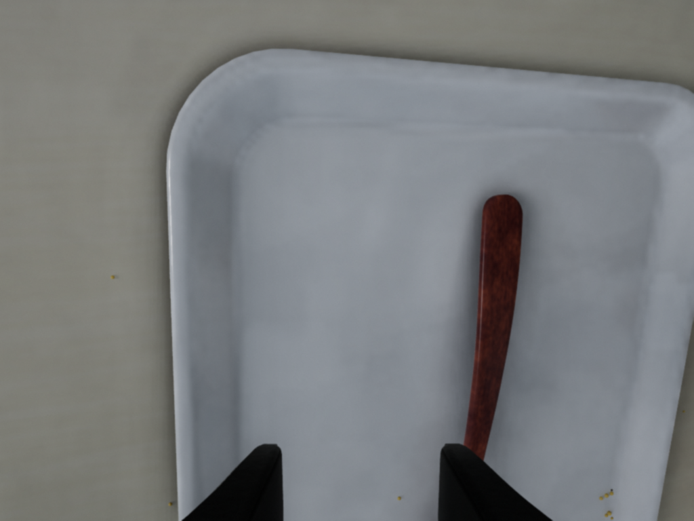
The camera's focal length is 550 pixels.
1. How far across, left or right, is the brown wooden spoon from the jaws in cm? Return JSON. Use signs: + is right.
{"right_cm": 4.5}
2. The brown wooden spoon — depth in cm? Return JSON.
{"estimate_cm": 18.6}
3. How far should the end effector advance along its axis to be level with the surface at 205,65 in cm? Return JSON.
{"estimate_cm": 4.6}
4. To center the surface at 534,281 on the gripper's axis, what sideways and vertical motion is required in cm? Return JSON. Use signs: + is right and up.
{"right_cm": 6.6, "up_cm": 2.8}
5. my fingertips and the surface at 112,22, less than 9 cm apart? Return JSON.
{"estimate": false}
